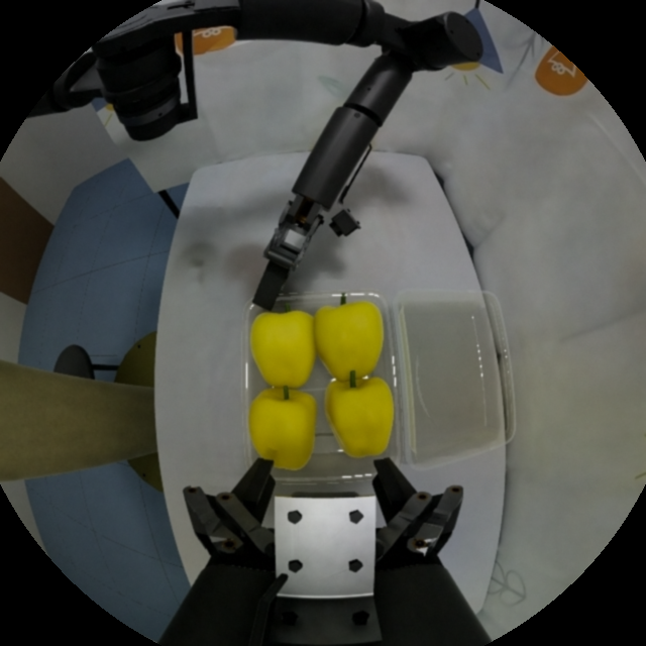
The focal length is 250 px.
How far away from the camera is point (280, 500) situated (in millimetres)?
54

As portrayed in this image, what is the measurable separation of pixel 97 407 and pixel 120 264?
1.435 metres

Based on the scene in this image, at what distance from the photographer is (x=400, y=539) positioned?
0.073 metres

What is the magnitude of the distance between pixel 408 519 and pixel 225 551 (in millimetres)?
78

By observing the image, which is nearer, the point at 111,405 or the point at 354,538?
the point at 354,538

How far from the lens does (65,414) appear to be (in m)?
0.180

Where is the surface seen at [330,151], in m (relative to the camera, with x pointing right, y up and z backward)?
(0.006, 0.143, -0.173)

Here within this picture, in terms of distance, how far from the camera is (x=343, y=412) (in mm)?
218

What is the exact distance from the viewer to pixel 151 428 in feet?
1.210

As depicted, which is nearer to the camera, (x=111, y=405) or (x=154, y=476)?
(x=111, y=405)

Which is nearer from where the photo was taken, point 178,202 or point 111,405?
point 111,405

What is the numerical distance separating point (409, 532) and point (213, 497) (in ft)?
0.347

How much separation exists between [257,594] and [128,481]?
4.914 ft

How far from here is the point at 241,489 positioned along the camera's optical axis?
4.52 inches

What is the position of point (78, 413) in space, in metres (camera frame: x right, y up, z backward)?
(-0.334, -0.123, -0.204)

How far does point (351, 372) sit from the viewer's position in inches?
9.63

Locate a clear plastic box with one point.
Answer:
[465,380]

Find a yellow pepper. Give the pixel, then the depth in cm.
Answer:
(281, 414), 21.4 cm

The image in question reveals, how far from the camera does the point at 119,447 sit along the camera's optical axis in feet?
0.901
